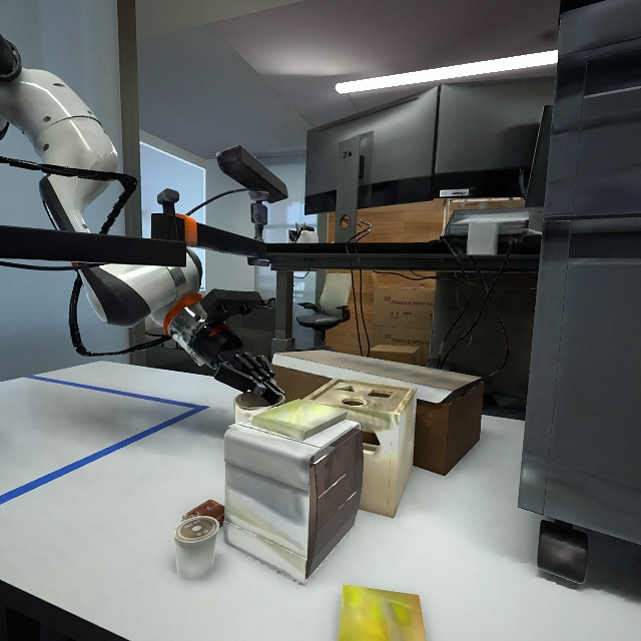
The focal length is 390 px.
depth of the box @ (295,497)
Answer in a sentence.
The range from the camera to the box @ (295,497) is 0.394 m.
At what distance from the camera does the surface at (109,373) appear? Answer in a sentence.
Measured from the camera, the surface at (109,373) is 1.207 m away.
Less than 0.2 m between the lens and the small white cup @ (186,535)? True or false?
False
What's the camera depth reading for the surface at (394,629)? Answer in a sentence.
The z-distance from the camera to the surface at (394,629) is 0.337 m.
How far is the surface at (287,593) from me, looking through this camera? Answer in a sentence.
The surface at (287,593) has a depth from the camera of 0.388 m.
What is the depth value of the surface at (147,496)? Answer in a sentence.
Seen from the camera, the surface at (147,496) lies at a depth of 0.549 m.
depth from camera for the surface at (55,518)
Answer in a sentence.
Looking through the camera, the surface at (55,518) is about 0.494 m away.
